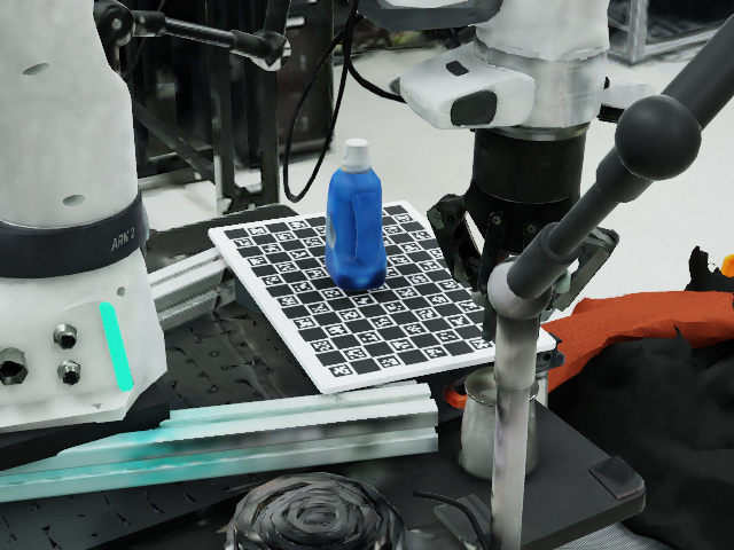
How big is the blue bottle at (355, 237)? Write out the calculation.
Actual size ≈ 10.1 cm
Opposite edges: (355, 174), (355, 290)
Size in the image = 290 - 174 = 116 px
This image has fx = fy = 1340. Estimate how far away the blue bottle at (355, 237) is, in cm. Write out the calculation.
Depth = focal length · actual size / size in the image = 1340 · 10.1 / 116 = 116.7 cm
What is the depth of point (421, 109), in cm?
85.4
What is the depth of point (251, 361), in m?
1.149
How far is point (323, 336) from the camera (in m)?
1.086
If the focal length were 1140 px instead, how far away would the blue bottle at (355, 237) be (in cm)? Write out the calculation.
Depth = focal length · actual size / size in the image = 1140 · 10.1 / 116 = 99.3 cm
